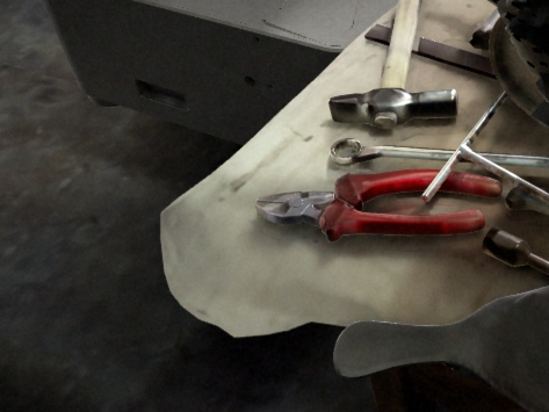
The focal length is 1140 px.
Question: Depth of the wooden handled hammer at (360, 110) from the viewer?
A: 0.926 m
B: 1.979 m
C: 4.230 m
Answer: A

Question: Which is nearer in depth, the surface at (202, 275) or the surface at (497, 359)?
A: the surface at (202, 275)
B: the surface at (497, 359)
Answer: B

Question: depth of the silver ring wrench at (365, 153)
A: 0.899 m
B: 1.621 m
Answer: A

